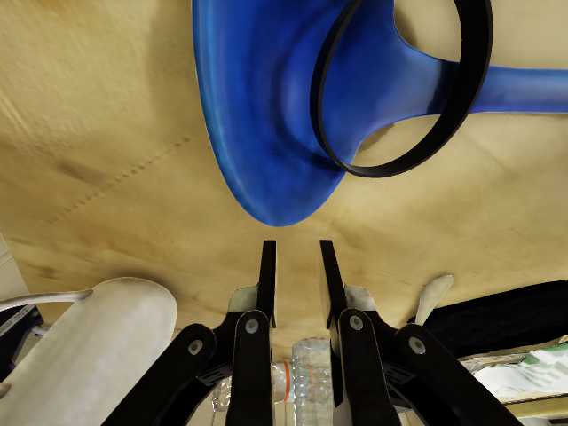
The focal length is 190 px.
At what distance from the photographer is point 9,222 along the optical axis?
0.13 m

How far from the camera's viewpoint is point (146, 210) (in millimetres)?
128

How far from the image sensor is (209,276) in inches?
6.86

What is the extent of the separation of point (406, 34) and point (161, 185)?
0.451 ft

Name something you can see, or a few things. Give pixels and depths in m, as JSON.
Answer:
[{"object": "black ring", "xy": [453, 113], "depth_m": 0.074}]

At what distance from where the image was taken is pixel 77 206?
126 millimetres

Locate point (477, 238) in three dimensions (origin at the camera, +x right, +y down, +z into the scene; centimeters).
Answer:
(14.3, 1.9, 14.4)

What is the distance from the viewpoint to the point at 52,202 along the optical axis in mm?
124

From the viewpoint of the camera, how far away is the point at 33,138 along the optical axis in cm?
9.9

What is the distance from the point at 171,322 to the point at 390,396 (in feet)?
1.32

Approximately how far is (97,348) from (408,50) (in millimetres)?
223

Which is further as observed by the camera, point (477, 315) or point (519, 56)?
point (477, 315)

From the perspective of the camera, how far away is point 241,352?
0.06m

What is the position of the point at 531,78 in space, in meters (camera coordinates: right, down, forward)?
(0.089, -0.048, 0.070)

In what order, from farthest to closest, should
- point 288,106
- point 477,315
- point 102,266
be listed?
point 477,315, point 102,266, point 288,106

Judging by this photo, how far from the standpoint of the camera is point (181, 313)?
0.719ft

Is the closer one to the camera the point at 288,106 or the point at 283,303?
the point at 288,106

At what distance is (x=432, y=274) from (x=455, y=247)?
36 millimetres
